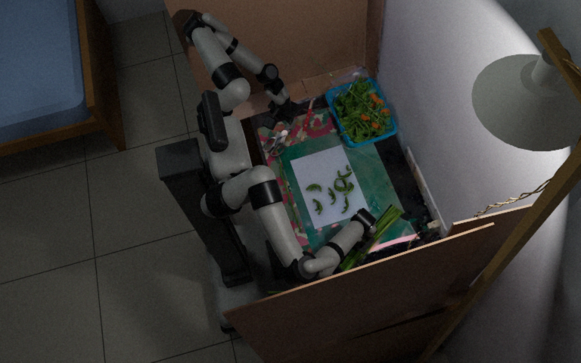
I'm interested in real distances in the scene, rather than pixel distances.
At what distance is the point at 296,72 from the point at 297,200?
21.56 inches

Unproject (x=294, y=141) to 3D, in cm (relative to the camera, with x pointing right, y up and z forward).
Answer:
(1.6, 16.0, 212.5)

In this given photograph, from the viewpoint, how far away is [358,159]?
2062 millimetres

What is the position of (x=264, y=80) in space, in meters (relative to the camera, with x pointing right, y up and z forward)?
(-0.089, 0.345, 1.843)

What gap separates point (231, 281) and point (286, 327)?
1.018m

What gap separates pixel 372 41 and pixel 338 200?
611 mm

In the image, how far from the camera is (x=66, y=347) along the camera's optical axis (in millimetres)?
2577

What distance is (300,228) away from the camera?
6.410 ft

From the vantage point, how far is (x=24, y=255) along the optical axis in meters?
2.819

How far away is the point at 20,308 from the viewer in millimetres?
2687

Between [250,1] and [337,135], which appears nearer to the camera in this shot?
[250,1]

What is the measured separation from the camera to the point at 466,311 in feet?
4.602

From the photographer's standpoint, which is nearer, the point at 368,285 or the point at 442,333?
the point at 368,285

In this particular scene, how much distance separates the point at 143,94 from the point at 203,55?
1.738 metres

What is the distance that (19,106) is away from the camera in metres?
2.674

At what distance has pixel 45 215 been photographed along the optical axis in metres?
2.917

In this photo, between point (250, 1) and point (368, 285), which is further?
point (250, 1)
